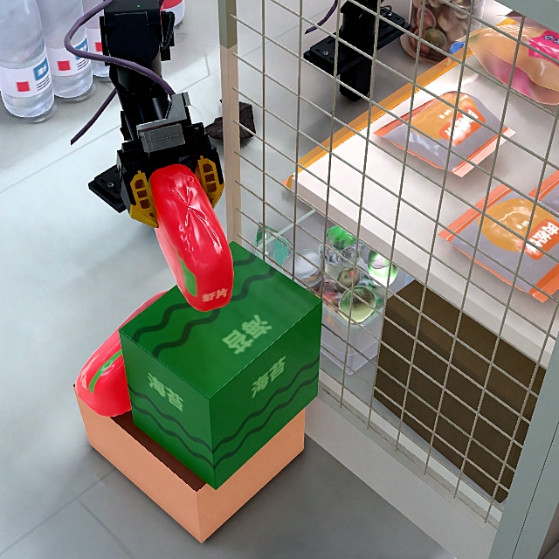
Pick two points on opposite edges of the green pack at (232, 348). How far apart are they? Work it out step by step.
Real span: about 28.8 cm
Edges: (144, 432), (300, 285)
Span in the image = sqrt((300 - 144)^2 + (432 - 285)^2) = 214 px
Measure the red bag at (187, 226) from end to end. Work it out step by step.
Real span: about 17.6 cm
Edges: (161, 168), (222, 306)
Span in the image = sqrt((222 - 161)^2 + (306 - 168)^2) = 151 px
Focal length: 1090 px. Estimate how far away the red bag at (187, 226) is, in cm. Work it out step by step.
Depth = focal length * real span / span in the image = 1090 * 17.6 / 151 = 127.0 cm
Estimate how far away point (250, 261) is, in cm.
138.0
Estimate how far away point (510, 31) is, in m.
1.409
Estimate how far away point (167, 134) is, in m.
1.179
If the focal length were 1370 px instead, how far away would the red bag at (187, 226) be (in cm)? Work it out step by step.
Depth = focal length * real span / span in the image = 1370 * 17.6 / 151 = 159.7 cm
